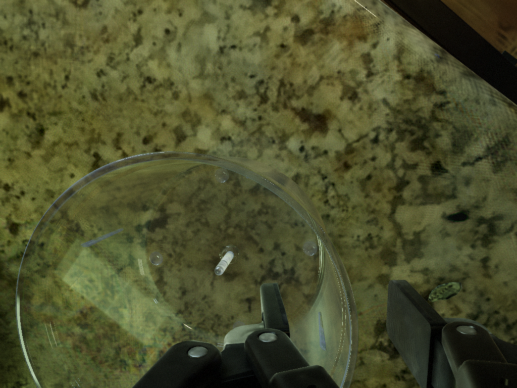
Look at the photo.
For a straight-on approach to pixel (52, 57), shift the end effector 14.8 centimeters left and 10.2 centimeters up.
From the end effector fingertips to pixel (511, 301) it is 14.9 centimeters.
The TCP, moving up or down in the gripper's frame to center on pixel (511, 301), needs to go 3.7 centimeters down.
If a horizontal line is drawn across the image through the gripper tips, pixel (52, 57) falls above it.
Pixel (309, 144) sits 11.6 centimeters from the gripper's fingertips.
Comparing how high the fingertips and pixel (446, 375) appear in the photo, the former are higher.
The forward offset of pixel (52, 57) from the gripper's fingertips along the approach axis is 13.3 centimeters.
